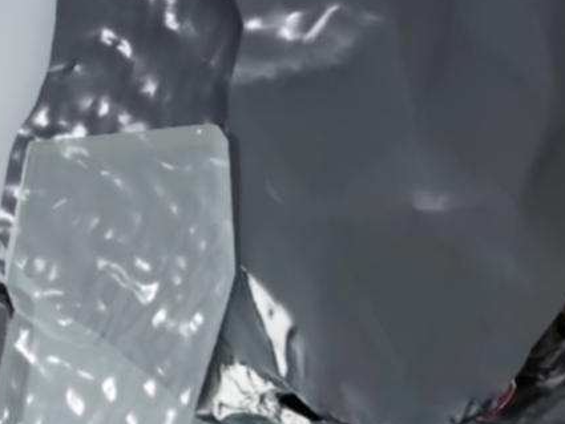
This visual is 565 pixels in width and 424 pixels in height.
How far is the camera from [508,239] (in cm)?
36.3

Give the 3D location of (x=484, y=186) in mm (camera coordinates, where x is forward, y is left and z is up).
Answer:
(371, -47, 6)

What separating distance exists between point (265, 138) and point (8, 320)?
0.251 ft

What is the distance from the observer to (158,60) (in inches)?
15.95

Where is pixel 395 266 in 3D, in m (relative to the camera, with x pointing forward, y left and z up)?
(0.362, -0.026, -0.012)

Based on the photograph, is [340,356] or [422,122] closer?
[340,356]

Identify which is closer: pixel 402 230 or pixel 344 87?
pixel 402 230

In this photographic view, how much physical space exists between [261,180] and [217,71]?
3.6 cm

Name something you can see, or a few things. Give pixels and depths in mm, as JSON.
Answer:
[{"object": "clear plastic bag", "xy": [117, 317], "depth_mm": 378}]

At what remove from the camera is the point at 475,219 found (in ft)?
1.206

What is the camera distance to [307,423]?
1.246 ft

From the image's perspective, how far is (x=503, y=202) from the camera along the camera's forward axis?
36.8 centimetres

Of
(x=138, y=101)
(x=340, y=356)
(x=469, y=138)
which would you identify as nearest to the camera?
(x=340, y=356)

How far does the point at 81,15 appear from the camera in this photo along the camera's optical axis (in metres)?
0.405

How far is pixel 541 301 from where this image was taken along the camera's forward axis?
357mm

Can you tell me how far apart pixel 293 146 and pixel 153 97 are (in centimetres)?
4.0

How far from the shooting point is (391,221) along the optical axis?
369mm
